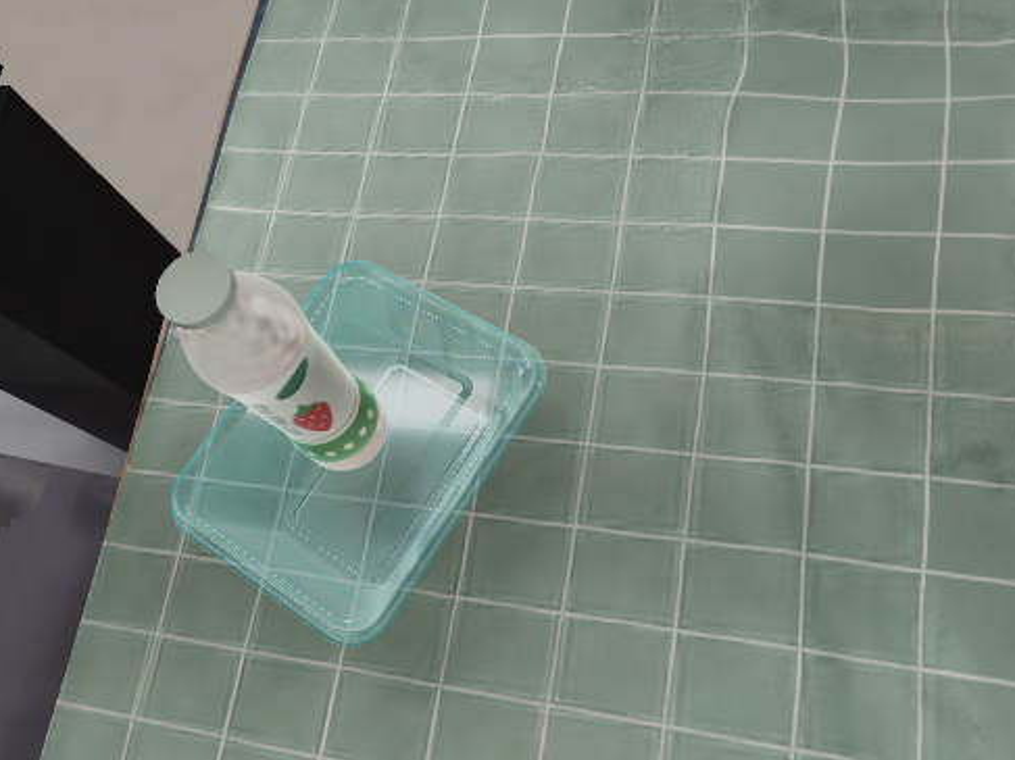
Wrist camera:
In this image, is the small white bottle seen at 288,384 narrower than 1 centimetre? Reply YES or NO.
NO
